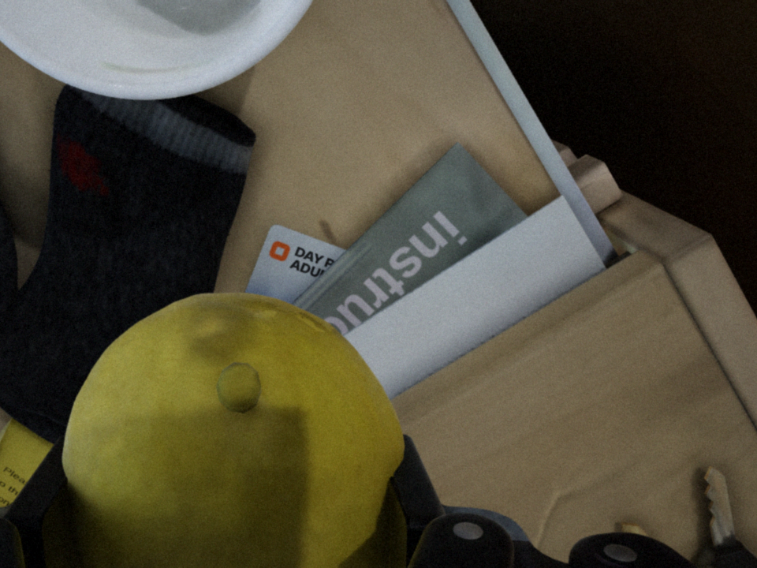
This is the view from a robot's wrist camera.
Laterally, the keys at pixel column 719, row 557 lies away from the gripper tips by 18.1 cm right.
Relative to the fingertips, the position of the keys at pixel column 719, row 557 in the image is lower.
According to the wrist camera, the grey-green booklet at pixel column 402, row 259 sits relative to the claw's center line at 2.1 cm up.
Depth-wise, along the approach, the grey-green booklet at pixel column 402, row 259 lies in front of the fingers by 15.2 cm.
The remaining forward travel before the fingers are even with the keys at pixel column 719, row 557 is 12.7 cm.
